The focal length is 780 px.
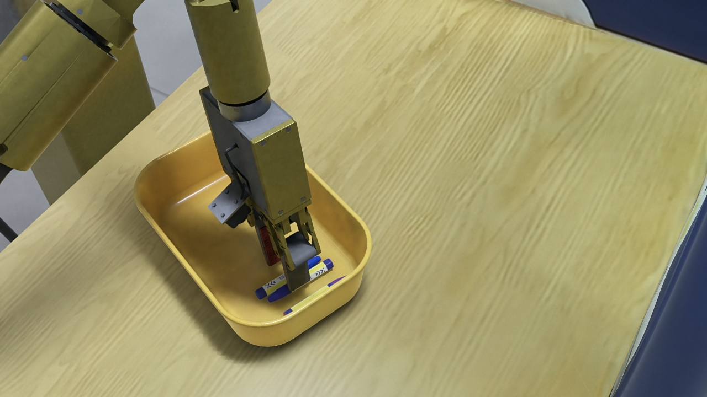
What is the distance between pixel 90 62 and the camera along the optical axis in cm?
53.4

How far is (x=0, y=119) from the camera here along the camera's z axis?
52.1 centimetres

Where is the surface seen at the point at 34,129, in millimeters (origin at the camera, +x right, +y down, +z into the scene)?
(-218, -47, 534)

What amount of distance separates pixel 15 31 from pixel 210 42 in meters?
0.130

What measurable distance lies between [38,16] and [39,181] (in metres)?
0.619

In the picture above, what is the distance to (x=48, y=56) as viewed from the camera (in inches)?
20.50

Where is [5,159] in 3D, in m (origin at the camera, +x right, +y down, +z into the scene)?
(-0.236, -0.026, 0.532)

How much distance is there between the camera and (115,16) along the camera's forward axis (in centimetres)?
53.2

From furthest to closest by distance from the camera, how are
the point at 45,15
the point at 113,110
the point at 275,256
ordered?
1. the point at 113,110
2. the point at 275,256
3. the point at 45,15

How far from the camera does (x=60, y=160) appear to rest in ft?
3.257

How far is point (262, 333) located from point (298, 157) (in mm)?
175

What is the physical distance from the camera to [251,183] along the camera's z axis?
658 mm

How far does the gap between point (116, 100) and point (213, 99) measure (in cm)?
37.8

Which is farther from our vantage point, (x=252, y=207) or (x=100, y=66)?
(x=252, y=207)

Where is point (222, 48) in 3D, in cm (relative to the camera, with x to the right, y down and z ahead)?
(-9.5, -10.9, 56.4)

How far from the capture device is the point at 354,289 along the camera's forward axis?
0.754m

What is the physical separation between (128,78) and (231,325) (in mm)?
400

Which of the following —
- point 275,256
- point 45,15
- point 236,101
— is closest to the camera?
point 45,15

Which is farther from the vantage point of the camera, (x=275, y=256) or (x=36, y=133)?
(x=275, y=256)

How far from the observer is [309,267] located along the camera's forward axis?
2.582 feet

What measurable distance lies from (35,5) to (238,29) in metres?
0.137

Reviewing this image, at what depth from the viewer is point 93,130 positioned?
957 mm

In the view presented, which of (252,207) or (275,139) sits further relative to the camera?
(252,207)
